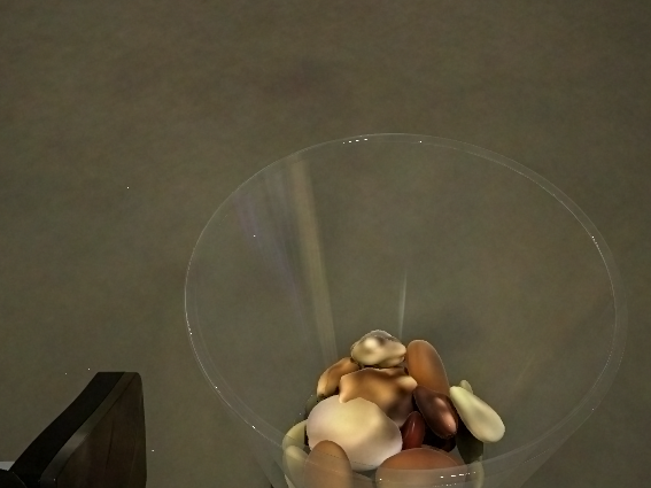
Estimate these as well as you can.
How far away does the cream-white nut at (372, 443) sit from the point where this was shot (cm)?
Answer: roughly 16.4 cm
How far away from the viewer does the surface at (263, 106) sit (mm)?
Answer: roughly 296 mm
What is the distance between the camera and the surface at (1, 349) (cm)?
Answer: roughly 22.1 cm
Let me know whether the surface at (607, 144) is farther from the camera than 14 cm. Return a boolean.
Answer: true
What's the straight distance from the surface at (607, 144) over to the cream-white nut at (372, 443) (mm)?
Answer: roughly 170 mm
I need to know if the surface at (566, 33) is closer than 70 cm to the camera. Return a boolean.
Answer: true
